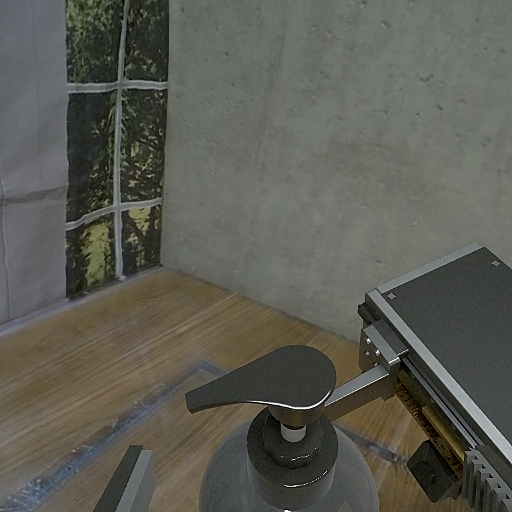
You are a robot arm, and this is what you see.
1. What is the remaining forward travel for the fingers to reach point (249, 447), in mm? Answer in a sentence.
Moving straight along its axis, the tool tip reaches the level of point (249, 447) after 28mm.
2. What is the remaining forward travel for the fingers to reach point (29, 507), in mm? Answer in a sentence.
Moving straight along its axis, the tool tip reaches the level of point (29, 507) after 284mm.
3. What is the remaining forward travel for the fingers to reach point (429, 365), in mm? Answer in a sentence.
Moving straight along its axis, the tool tip reaches the level of point (429, 365) after 107mm.
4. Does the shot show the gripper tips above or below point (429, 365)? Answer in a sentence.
The gripper tips appear below point (429, 365) in the shot.
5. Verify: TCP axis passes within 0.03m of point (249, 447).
Yes
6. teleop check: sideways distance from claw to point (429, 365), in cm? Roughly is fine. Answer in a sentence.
For the fingers to line up with point (429, 365), the hand should shift 7cm right.
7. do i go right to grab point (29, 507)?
No
